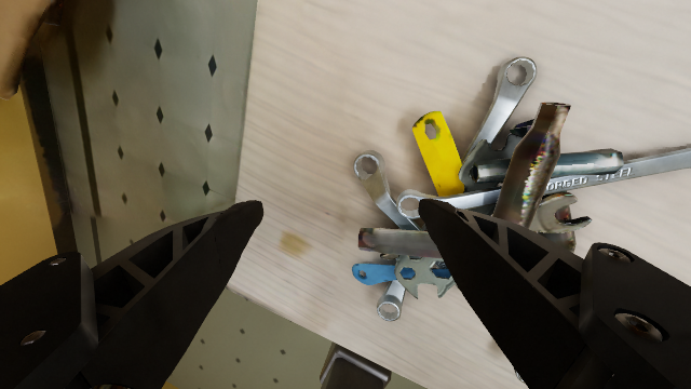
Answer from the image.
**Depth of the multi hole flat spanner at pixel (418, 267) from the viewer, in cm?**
19.6

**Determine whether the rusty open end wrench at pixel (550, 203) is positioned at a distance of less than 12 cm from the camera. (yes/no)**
no

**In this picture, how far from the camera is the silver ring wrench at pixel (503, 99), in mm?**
159

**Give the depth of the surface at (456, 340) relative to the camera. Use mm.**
246

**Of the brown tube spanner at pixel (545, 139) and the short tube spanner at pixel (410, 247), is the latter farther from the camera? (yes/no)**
yes

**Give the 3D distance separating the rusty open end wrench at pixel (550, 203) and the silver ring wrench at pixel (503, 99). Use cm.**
7.6

